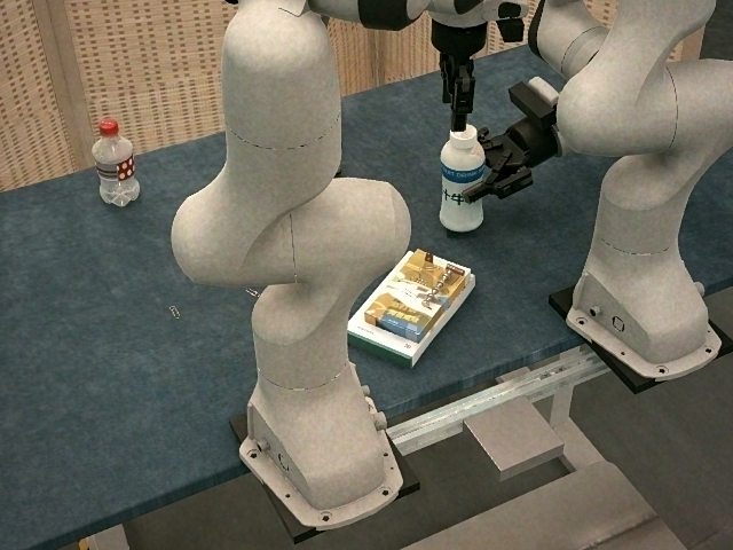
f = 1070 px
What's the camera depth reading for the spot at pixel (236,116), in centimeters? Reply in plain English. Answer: I'd say 95 cm.
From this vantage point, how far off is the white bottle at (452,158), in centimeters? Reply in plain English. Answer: I'd say 158 cm.
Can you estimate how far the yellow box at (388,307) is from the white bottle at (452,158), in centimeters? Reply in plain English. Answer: Around 25 cm, point to point.
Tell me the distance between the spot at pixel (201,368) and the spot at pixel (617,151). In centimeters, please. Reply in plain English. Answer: About 63 cm apart.
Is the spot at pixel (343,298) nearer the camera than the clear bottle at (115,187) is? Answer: yes
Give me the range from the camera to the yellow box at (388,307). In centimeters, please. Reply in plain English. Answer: The yellow box at (388,307) sits about 150 cm away.
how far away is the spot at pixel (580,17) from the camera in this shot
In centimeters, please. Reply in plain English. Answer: 159 cm or so.
